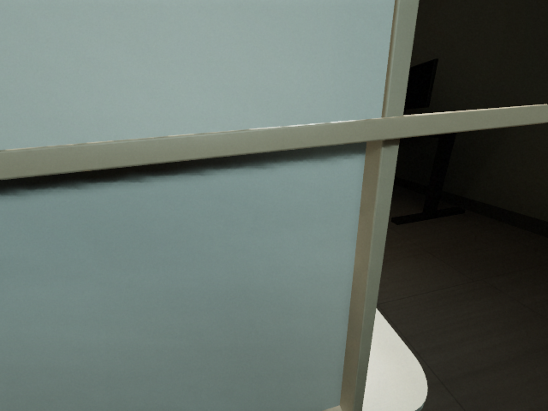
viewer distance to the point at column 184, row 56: 6.8 cm
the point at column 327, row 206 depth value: 11.1 cm
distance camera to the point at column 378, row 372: 22.2 cm
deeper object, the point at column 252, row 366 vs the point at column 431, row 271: the point at column 431, row 271
